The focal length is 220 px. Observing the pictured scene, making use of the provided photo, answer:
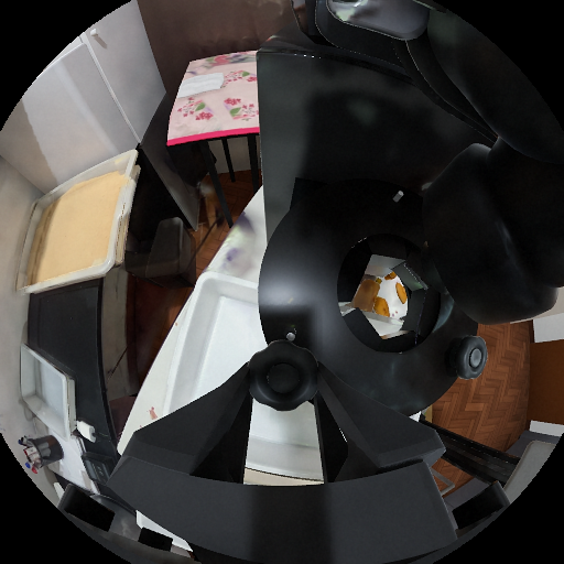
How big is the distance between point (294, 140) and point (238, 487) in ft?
0.70

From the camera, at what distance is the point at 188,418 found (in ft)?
0.16

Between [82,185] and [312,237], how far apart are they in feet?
2.43

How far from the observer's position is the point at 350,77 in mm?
96

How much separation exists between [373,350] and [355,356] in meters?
0.01

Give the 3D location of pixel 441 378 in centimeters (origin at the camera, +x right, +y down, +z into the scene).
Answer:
(13.0, 7.9, 13.4)

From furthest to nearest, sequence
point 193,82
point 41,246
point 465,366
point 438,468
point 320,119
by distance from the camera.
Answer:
point 438,468 > point 193,82 > point 41,246 > point 320,119 > point 465,366

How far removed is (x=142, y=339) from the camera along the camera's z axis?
107.0 centimetres

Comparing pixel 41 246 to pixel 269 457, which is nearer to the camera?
pixel 269 457

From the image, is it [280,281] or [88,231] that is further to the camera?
[88,231]

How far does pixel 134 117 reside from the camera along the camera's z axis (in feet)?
1.59

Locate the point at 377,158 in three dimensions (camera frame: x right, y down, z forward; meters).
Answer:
(0.085, -0.111, 0.163)

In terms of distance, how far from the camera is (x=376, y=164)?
0.17m

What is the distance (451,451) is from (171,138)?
1.30 metres

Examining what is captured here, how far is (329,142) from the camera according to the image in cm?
16.0

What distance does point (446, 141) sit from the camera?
4.61 inches

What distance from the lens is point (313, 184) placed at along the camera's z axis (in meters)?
0.21
